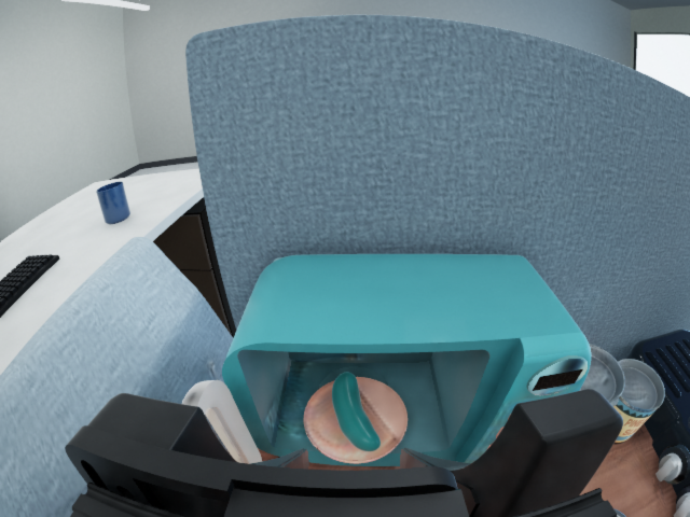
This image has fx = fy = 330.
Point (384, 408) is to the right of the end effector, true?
Yes

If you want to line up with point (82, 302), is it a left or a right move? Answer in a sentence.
To bring the tool in line with point (82, 302), nudge it left.

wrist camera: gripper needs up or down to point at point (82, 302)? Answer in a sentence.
To be aimed dead at point (82, 302), I should move in my camera view up.

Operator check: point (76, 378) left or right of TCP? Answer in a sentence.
Relative to my fingers, point (76, 378) is on my left.

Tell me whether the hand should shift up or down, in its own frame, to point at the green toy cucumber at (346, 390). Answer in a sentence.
In the tool frame, the vertical direction toward the green toy cucumber at (346, 390) is down.

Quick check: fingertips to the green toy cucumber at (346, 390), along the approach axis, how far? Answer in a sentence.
Projected onto the approach axis, the distance from the fingertips to the green toy cucumber at (346, 390) comes to 90 mm.

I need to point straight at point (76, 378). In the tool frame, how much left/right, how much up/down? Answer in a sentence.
In the gripper frame, pointing the fingers straight at point (76, 378) calls for a shift of 222 mm left and 14 mm down.

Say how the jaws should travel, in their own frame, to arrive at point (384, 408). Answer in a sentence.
In the gripper's own frame, the offset from the fingertips to point (384, 408) is 26 mm right, 53 mm down and 94 mm forward.

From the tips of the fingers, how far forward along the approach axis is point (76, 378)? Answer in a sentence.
Only counting the approach direction, point (76, 378) is forward of the fingertip plane by 42 mm.

